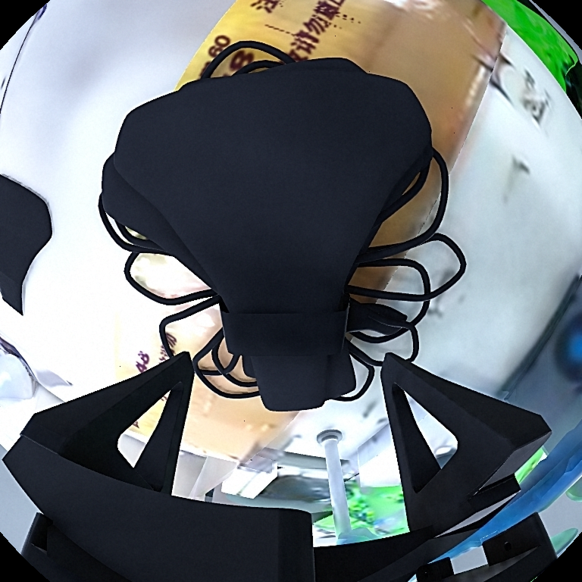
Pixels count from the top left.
Need depth of point x=264, y=85 from the camera. Answer: 9.0 centimetres
Say the depth of point x=463, y=105. Answer: 11.7 centimetres
Point x=53, y=189 vs point x=364, y=125: is the first one nearer the camera? Yes or no? Answer: No
Distance from point x=236, y=124 to point x=549, y=204? Answer: 27.9 centimetres
Give me the range from the camera to point x=549, y=204. Answer: 15.2 centimetres
distance from camera to point x=215, y=28? Answer: 9.7 centimetres
Guess how far point x=236, y=124 is from the lens. Answer: 9.8 centimetres
How much is the distance from point x=364, y=125 to point x=264, y=85? Answer: 4.9 centimetres
